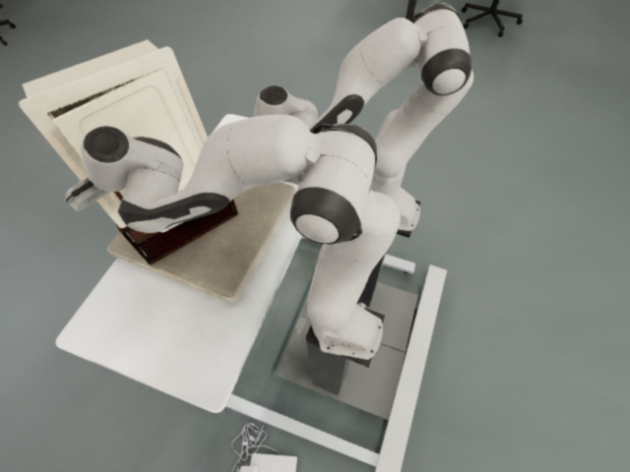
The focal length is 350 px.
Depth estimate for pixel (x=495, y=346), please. 1.90 m
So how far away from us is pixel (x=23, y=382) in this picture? 1.86 m
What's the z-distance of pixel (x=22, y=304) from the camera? 2.10 m
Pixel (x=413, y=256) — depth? 2.22 m
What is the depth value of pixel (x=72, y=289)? 2.15 m
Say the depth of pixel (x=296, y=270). 2.18 m
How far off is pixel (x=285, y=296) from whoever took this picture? 2.09 m
